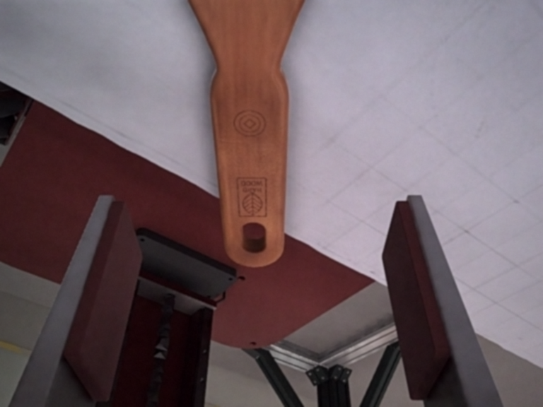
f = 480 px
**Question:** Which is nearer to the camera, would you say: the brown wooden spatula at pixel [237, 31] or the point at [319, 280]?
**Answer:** It looks like the brown wooden spatula at pixel [237, 31] is nearer.

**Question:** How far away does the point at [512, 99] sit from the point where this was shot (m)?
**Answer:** 0.158 metres or so.

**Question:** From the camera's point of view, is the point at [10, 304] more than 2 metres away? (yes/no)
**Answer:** no

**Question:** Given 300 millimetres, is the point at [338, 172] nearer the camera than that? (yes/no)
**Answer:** yes

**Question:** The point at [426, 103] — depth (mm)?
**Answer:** Depth: 159 millimetres.

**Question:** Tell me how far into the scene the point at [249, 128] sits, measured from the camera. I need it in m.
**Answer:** Somewhere near 0.155 metres.

